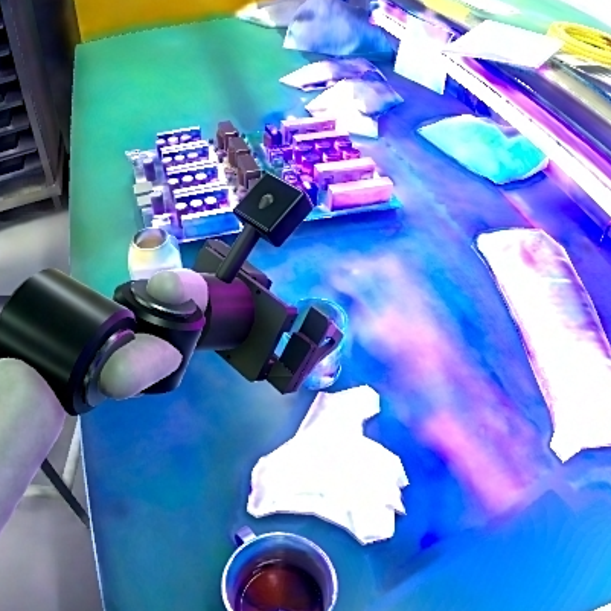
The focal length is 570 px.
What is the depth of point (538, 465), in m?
0.519
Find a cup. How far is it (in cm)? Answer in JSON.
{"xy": [288, 595], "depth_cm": 43.4}
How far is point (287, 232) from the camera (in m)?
0.388
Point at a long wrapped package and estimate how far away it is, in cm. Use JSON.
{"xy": [563, 339], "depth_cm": 58.3}
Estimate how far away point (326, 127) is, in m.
0.840
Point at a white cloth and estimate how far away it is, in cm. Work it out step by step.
Location: (329, 463)
Endpoints: (283, 444), (406, 476)
Size in pixels = √((406 - 283)² + (476 - 444)²) = 127 px
Actual size ≈ 11.8 cm
Depth = focal length · actual size / size in pixels = 570 · 11.8 / 127 = 53.0 cm
